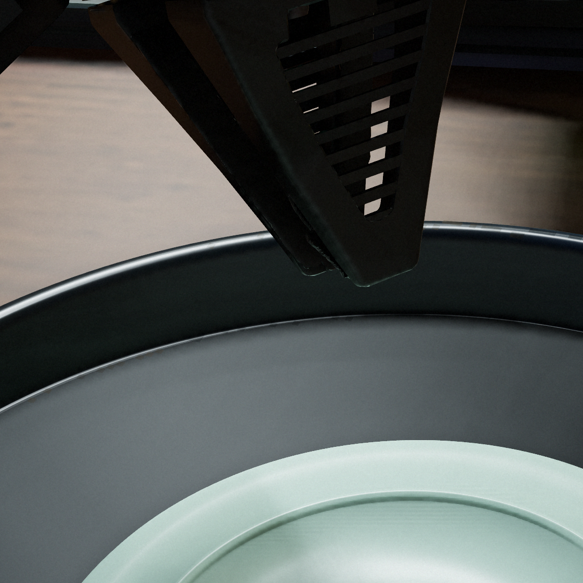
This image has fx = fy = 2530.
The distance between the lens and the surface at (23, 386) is 70.2 centimeters.
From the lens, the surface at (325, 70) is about 58.6 centimeters away.
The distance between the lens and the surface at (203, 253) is 71.3 centimeters.
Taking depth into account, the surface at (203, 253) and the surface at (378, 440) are 7.7 centimeters apart.
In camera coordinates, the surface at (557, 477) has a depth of 62.5 centimeters.
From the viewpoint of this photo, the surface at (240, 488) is 63.2 centimeters away.
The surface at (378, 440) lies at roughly 67.9 centimeters from the camera.
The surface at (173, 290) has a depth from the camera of 71.3 centimeters.
